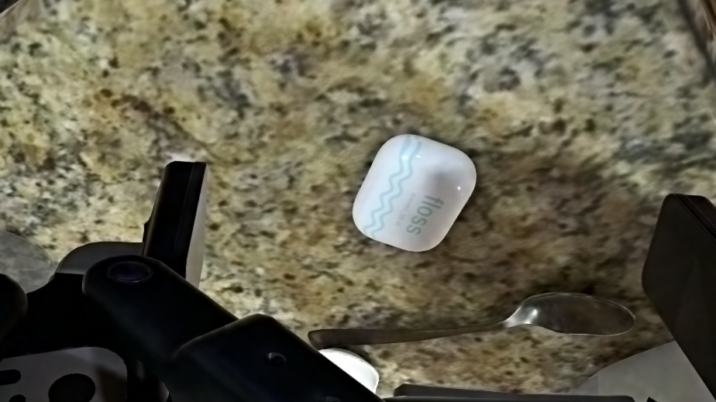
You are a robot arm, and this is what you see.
How far sideways must you move the gripper to be aligned with the little white box located at <432, 190>? (in millimeters) Tell me briefly.
=> Roughly 32 millimeters right.
How far sideways must you move the gripper to be aligned with the metal spoon located at <603, 315>? (in millimeters) Tell me briefly.
=> Roughly 124 millimeters right.
How far sideways must you move the gripper to be aligned with the point at <631, 121>? (in millimeters) Tell me briefly.
=> Roughly 112 millimeters right.
How far sideways must you move the gripper to be aligned with the point at <656, 368>? (in millimeters) Tell me briefly.
=> Roughly 155 millimeters right.
How far sideways must you move the gripper to be aligned with the point at <702, 132>? (in millimeters) Tell me briefly.
=> Roughly 140 millimeters right.
